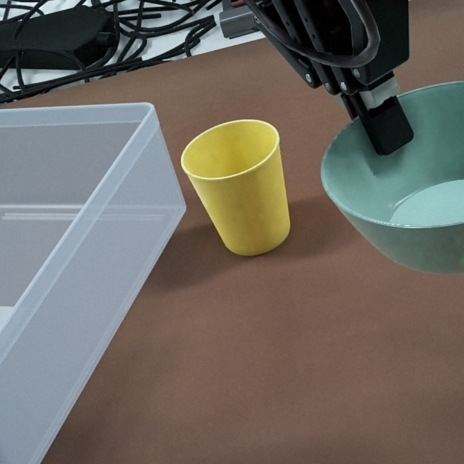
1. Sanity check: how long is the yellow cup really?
roughly 10.6 centimeters
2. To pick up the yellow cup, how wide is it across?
roughly 6.7 centimeters
